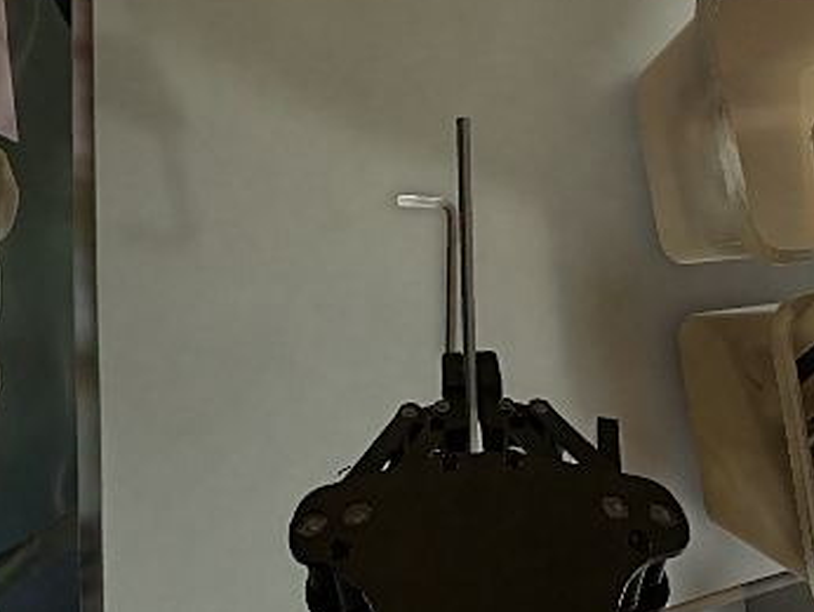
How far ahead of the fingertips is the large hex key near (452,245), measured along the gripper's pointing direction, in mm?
141 mm
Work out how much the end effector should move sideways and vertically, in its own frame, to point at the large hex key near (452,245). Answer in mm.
1 mm to the left; 11 mm down
